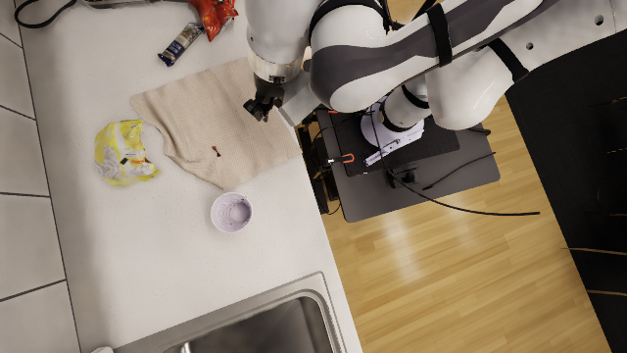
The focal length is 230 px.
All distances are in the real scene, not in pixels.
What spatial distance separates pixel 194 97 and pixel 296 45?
0.47 metres

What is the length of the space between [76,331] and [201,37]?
2.684 ft

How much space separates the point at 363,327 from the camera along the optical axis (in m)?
1.47

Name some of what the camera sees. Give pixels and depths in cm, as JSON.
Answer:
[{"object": "beige towel", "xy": [219, 157], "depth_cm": 64.6}, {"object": "snack bar wrapper", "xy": [176, 50], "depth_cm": 66.0}, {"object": "black power cord", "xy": [70, 4], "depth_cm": 62.7}, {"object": "yellow snack wrapper", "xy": [126, 162], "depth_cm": 55.7}, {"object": "plastic cup", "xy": [234, 218], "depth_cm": 63.1}]

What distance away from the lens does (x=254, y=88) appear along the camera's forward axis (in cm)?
69.7

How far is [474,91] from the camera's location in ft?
1.33

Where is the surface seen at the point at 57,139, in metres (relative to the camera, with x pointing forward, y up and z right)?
(0.587, 0.093, -0.650)

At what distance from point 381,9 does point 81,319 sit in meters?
0.85

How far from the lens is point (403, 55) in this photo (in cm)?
23.0

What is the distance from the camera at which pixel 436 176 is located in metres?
0.85

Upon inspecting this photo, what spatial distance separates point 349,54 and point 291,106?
14.7cm

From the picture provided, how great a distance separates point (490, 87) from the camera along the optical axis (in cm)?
39.8

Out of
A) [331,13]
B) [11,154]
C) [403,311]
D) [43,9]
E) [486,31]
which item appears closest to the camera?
[486,31]

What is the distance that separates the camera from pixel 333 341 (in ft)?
2.06

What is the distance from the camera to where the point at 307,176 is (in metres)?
0.69

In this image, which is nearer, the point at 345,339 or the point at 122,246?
the point at 122,246

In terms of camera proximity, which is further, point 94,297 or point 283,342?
point 283,342

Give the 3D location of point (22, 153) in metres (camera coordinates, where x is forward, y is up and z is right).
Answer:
(0.523, 0.052, -0.659)
